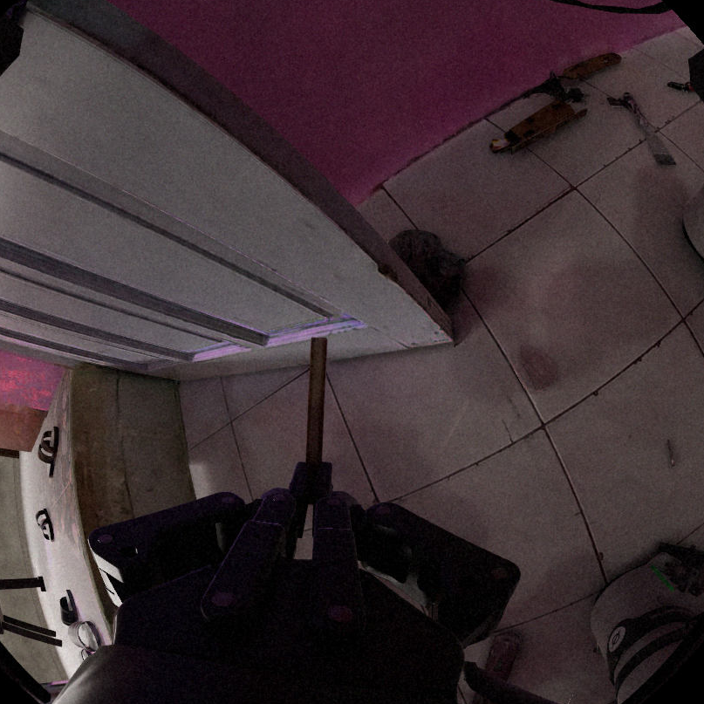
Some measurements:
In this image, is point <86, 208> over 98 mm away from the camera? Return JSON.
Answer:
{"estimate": true}
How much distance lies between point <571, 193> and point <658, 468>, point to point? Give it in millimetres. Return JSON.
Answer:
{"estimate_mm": 482}
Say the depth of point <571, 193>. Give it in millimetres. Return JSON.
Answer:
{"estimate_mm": 445}
